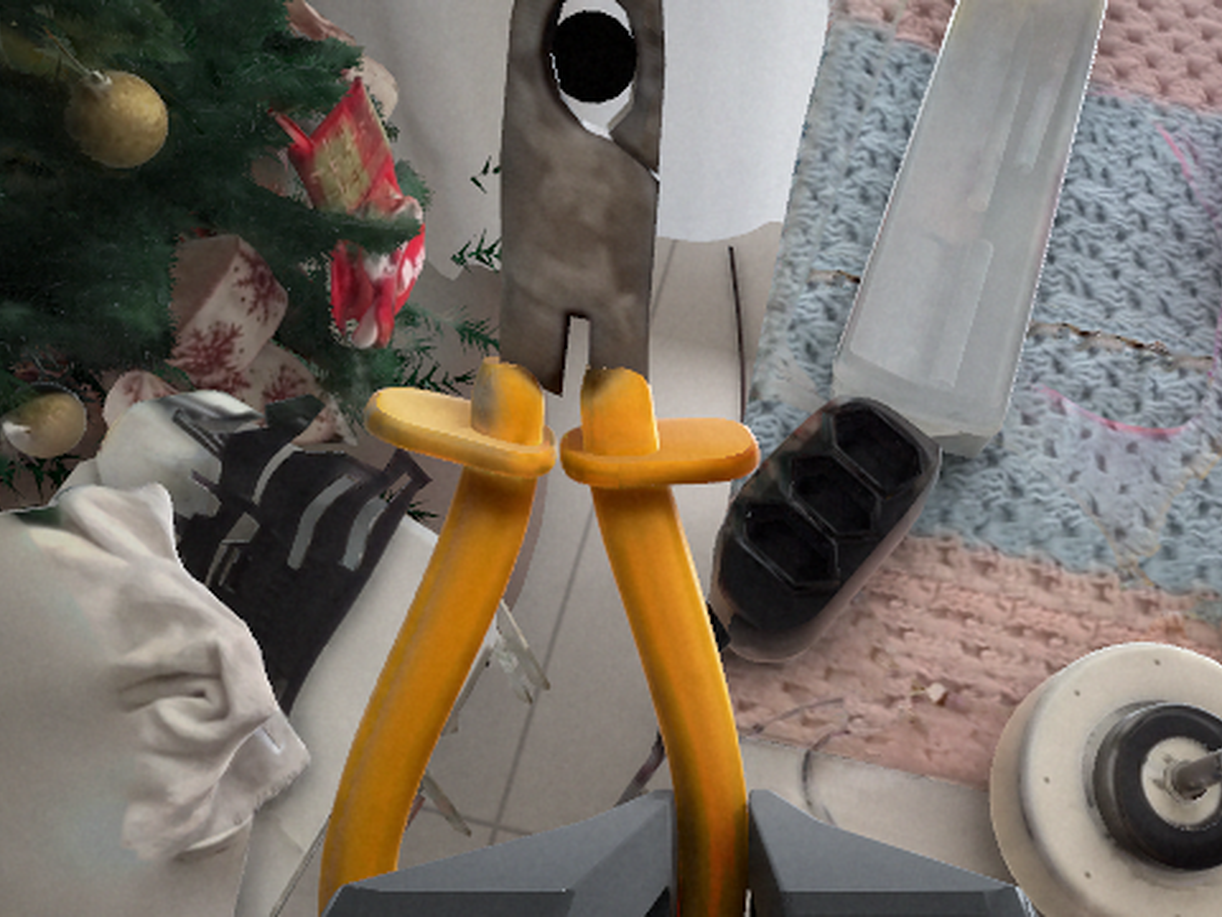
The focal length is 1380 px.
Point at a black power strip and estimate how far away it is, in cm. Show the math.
Location: (859, 449)
Edge pixels: (725, 627), (903, 416)
Span in the image = √((903 - 725)² + (627 - 416)²) = 276 px
Real span ≈ 9.2 cm
Depth = focal length × real span / span in the image = 1380 × 9.2 / 276 = 46.0 cm
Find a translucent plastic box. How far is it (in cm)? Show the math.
Location: (925, 357)
Edge pixels: (891, 193), (1051, 233)
Span in the image = √((1051 - 891)² + (233 - 193)²) = 165 px
Real span ≈ 5.8 cm
Depth = focal length × real span / span in the image = 1380 × 5.8 / 165 = 48.5 cm
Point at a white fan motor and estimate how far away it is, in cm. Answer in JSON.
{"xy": [1200, 821], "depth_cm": 38.8}
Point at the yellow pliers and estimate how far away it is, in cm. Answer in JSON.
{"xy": [581, 238], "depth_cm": 15.2}
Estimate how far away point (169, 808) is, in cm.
43.1
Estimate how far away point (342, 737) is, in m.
0.506
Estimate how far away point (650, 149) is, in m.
0.151
